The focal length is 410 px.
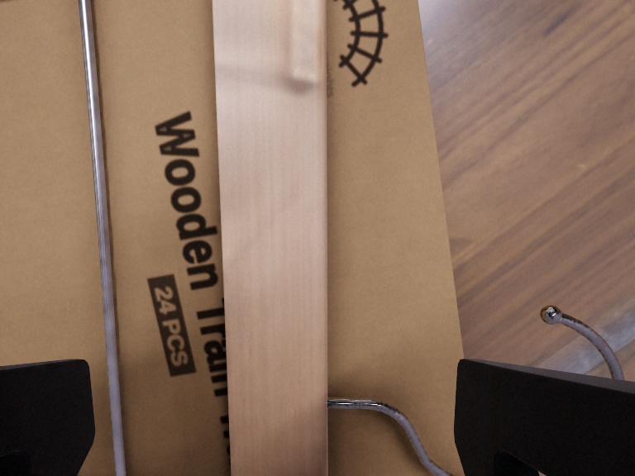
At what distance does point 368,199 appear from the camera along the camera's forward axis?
0.121 metres

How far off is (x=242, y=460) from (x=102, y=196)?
8.5 cm

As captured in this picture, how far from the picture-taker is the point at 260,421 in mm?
117

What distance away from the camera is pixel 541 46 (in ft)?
0.579

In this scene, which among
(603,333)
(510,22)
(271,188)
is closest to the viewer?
(271,188)

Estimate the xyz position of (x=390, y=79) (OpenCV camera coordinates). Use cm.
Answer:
(2.1, -4.4, 11.6)

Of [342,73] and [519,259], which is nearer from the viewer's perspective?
[342,73]

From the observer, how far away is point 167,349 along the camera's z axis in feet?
0.414

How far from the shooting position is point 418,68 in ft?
0.380

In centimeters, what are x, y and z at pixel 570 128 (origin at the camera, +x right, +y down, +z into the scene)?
(11.1, -4.8, 18.2)

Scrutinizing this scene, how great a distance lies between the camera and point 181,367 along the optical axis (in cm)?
12.7

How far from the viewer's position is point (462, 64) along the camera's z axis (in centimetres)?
17.7

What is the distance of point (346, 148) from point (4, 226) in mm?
102

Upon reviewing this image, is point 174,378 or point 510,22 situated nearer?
point 174,378

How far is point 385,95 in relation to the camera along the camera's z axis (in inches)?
4.60

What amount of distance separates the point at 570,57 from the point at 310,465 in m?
0.190

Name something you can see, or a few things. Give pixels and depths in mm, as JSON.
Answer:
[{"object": "wooden hanger", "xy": [284, 388], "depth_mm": 115}]

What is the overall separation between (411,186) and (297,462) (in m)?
0.086
